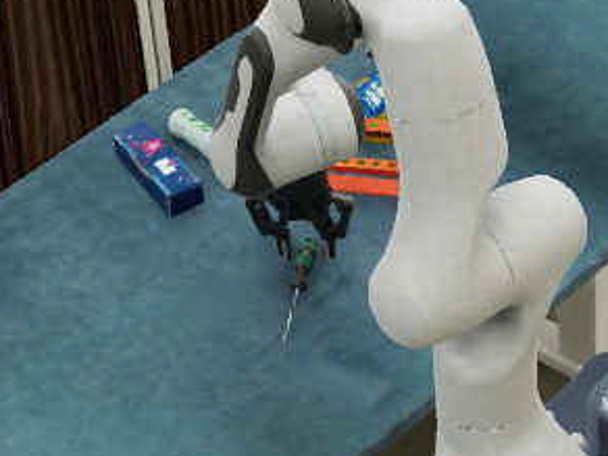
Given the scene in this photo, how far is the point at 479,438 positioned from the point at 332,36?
0.494 meters

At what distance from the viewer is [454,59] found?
7.467 ft

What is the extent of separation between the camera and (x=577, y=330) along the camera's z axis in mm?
3733

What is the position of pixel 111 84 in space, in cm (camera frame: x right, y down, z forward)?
(-31.0, -23.2, 381.5)

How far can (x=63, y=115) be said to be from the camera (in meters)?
3.740

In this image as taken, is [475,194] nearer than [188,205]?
Yes

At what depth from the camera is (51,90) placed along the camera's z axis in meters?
3.683

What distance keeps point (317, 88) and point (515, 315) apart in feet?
1.302

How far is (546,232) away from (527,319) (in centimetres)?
10.3

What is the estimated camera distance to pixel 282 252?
2.949 metres

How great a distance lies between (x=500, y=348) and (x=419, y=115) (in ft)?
1.004

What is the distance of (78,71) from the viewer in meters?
3.722

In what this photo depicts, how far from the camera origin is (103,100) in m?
3.813

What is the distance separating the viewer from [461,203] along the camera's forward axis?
91.94 inches

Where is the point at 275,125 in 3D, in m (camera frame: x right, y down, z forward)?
(-0.032, -0.115, 2.657)

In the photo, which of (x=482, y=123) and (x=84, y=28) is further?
(x=84, y=28)

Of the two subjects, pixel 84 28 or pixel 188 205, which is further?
pixel 84 28
